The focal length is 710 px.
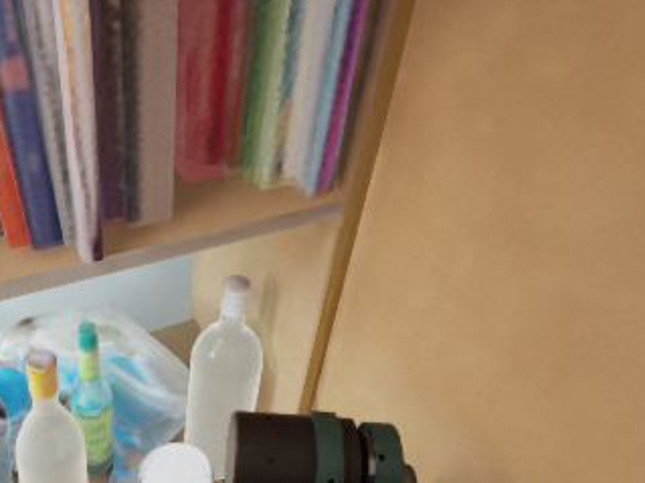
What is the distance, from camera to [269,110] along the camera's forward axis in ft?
1.871

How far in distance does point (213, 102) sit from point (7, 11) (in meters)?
0.200

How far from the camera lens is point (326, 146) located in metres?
0.581

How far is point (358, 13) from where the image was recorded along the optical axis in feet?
1.690

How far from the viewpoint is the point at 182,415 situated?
90.2 centimetres

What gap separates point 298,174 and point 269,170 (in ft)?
0.087

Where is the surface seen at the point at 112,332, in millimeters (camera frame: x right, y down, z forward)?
(-245, 105, 800)

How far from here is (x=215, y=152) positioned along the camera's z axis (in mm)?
597

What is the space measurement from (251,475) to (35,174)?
24.6 cm

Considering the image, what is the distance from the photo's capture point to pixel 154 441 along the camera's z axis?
90.0cm

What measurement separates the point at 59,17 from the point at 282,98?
20.6 cm

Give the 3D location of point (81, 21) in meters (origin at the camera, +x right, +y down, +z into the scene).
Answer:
(-0.139, -0.127, 0.390)

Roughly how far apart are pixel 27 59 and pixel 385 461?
0.338m

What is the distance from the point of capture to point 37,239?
1.631ft

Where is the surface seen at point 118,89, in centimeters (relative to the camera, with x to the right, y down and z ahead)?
(-14.1, -10.4, 47.0)

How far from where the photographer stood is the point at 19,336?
30.02 inches

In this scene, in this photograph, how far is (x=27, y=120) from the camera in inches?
17.19
